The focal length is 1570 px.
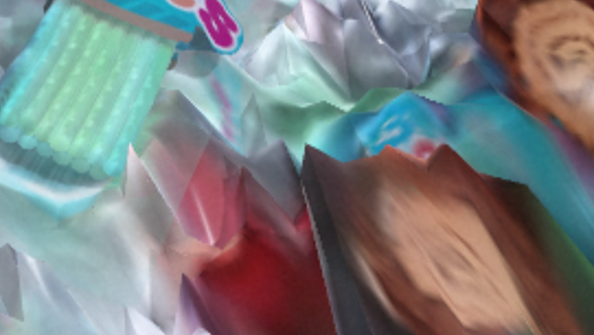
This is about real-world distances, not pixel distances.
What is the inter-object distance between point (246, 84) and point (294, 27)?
0.031 m

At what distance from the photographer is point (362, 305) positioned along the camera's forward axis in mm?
244

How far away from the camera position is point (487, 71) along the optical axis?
35.3 cm

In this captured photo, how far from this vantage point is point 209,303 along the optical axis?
292 millimetres

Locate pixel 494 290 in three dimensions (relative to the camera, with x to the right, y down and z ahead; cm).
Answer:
(3.4, 2.1, 27.1)

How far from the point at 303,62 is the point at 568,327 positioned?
0.338 feet

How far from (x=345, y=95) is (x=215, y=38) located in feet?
0.150

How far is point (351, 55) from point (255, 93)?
35mm

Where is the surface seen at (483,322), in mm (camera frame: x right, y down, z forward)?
(31, 26, 263)

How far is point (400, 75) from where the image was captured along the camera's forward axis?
0.367m

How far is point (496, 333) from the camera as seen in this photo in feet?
0.865

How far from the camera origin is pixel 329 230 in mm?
248

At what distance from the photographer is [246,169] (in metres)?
0.310

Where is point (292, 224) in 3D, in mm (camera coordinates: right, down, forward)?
(-1, 11, 315)

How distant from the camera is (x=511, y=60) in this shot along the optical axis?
35.5cm

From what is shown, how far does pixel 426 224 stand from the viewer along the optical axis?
0.871ft

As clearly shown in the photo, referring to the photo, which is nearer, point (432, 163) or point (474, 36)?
point (432, 163)

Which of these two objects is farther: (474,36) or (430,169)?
(474,36)

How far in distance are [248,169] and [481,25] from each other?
7.3cm

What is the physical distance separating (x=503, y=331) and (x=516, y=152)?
83 millimetres
